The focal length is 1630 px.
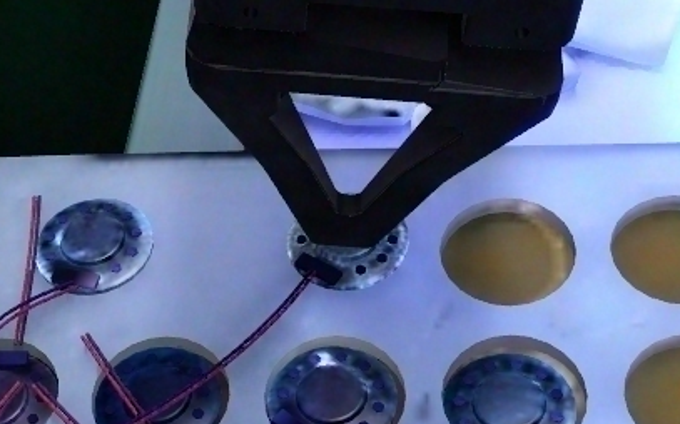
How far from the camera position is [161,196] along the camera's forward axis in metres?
0.417

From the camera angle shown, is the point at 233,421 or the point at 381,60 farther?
the point at 233,421

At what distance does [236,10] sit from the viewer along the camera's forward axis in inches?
10.60

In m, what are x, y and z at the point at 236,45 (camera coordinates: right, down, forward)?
(-0.018, -0.029, 0.283)

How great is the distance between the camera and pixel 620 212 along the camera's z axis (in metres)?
0.403

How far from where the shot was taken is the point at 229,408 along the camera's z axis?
37.6 centimetres

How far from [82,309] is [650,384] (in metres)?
0.136

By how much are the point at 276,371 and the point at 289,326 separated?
0.038 ft

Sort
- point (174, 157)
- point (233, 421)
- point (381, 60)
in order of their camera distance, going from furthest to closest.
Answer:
1. point (174, 157)
2. point (233, 421)
3. point (381, 60)

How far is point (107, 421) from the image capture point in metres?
0.378

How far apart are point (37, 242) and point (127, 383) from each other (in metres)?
0.049

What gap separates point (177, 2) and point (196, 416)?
275mm

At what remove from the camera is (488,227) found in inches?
16.15

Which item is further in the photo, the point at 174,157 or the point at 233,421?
the point at 174,157

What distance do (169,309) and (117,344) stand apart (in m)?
0.015

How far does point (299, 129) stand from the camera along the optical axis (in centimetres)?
32.5

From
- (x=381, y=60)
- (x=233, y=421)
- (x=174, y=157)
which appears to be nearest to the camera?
(x=381, y=60)

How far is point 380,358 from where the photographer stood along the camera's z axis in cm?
38.6

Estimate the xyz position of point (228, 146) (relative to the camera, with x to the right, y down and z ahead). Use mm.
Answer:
(-39, -23, 569)

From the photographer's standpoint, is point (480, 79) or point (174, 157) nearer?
point (480, 79)

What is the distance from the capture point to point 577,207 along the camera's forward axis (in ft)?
1.328

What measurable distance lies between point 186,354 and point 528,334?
0.266ft

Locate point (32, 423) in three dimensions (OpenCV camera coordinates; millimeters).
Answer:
(-72, 50, 378)
